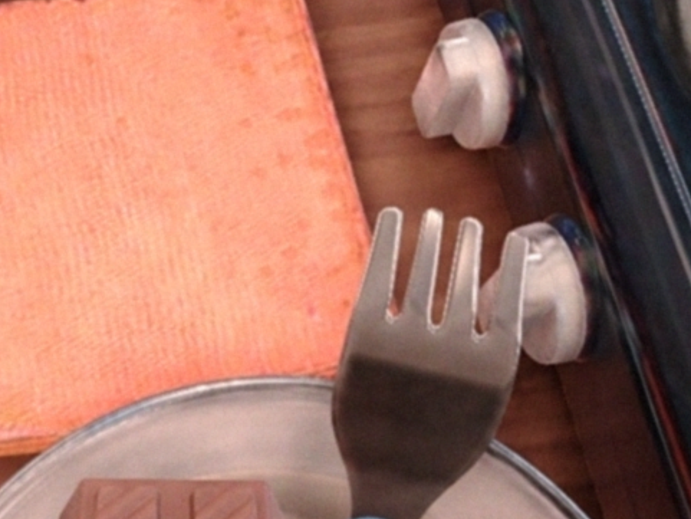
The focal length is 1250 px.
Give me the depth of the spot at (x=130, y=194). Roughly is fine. 10 inches.
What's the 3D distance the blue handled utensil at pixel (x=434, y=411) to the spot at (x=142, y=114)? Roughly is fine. 4 inches.
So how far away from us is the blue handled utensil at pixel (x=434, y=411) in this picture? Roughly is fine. 8 inches.
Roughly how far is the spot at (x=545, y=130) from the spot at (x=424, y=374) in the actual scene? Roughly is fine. 3 inches.
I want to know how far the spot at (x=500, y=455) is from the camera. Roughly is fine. 8 inches.
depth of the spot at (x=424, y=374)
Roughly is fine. 8 inches.
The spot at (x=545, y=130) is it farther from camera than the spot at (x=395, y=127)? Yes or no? No.
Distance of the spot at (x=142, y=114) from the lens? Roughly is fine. 10 inches.
